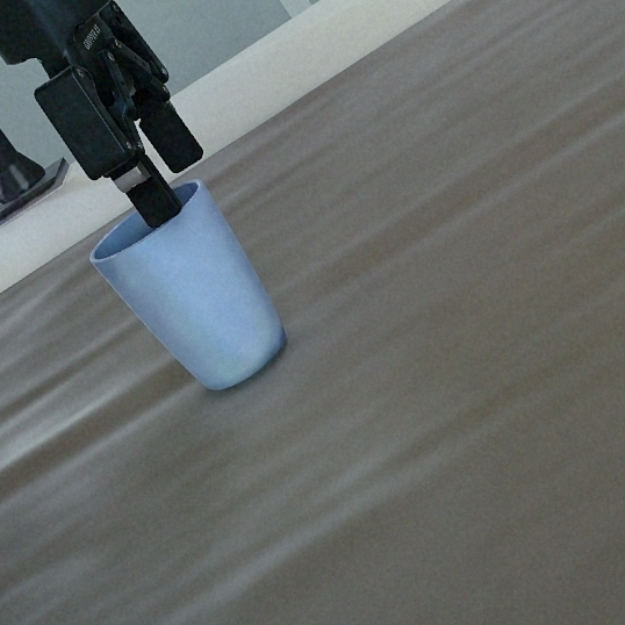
Input: the camera and the blue cup located at (195, 287) more than 2.6 meters apart? (yes/no)
Output: No.
Input: The spot at pixel (73, 337) or the spot at pixel (487, 455), farther from camera?
Output: The spot at pixel (73, 337).
Input: Please tell me the depth of the spot at pixel (457, 205) as seen from the camera. I need it in meters.
Output: 1.64 meters.
Input: Where along the depth axis is the spot at pixel (425, 103), counting from the camera in meters?
Output: 1.89 meters.
Input: How much more distant than the spot at pixel (589, 576) is the spot at pixel (196, 560) in meters?
Output: 0.29 meters.
Input: How much is the distance from the blue cup located at (195, 287) to the spot at pixel (73, 337) in meters?
Output: 0.38 meters.
Input: Say the depth of the spot at pixel (454, 78). I need it in meters.
Output: 1.90 meters.
